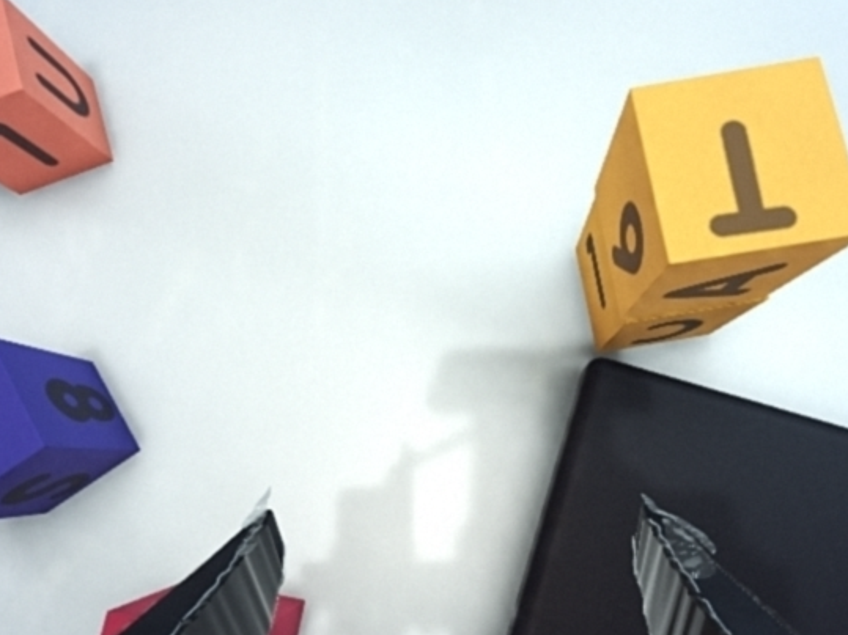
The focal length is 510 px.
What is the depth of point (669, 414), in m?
0.190
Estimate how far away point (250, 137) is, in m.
0.247
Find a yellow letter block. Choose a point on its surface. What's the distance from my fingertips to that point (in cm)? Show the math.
Where the fingertips would meet: pixel (456, 532), depth ~ 10.4 cm
Yellow letter block: pixel (774, 186), depth ~ 12.5 cm
Forward = object depth - fingertip depth = 12.5 - 10.4 = 2.1 cm
Right of the fingertips ~ 7.8 cm
Down from the fingertips ~ -7.9 cm
Total distance = sqrt(forward**2 + right**2 + down**2) = sqrt(2.1**2 + 7.8**2 + (-7.9)**2) = 11.3 cm
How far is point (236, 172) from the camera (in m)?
0.244
